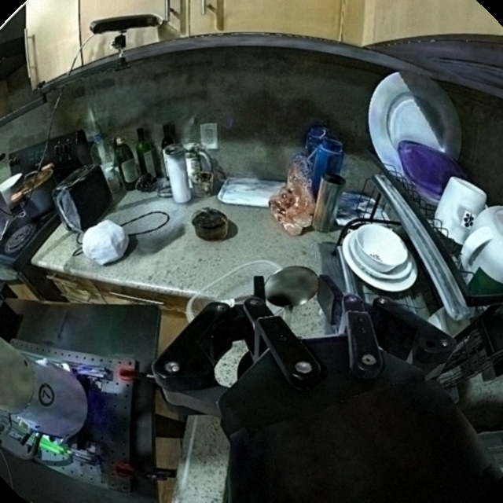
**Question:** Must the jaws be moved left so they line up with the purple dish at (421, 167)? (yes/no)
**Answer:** no

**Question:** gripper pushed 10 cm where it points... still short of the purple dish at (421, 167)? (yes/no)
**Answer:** yes

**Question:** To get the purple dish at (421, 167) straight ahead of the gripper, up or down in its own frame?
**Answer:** up

